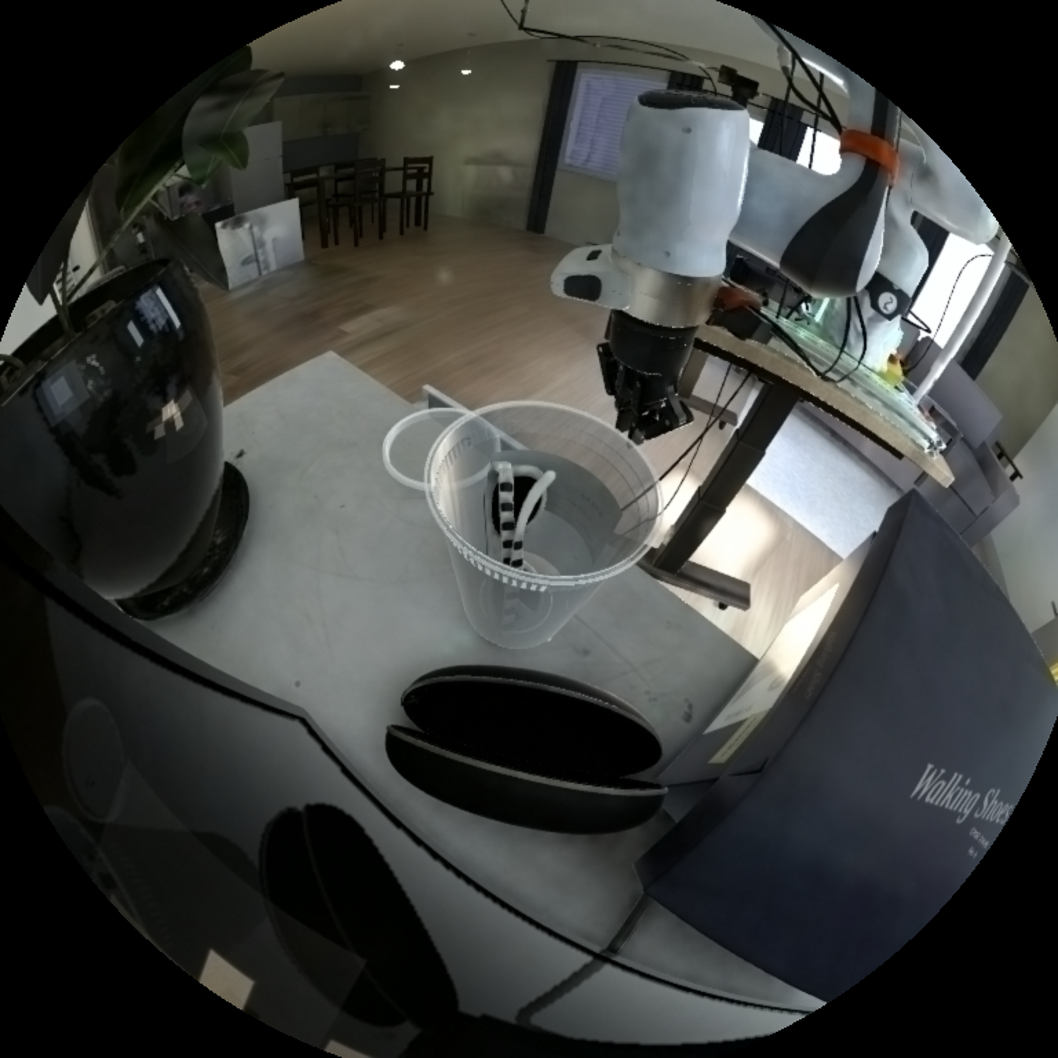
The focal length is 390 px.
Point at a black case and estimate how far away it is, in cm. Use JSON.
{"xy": [507, 732], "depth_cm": 23.0}
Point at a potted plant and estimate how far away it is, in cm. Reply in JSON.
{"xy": [135, 379], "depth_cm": 10.7}
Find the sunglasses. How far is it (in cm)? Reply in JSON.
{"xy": [510, 489], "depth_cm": 23.0}
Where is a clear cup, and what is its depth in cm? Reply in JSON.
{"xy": [621, 489], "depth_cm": 21.7}
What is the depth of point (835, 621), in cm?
16.1
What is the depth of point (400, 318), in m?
1.76
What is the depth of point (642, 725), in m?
0.19
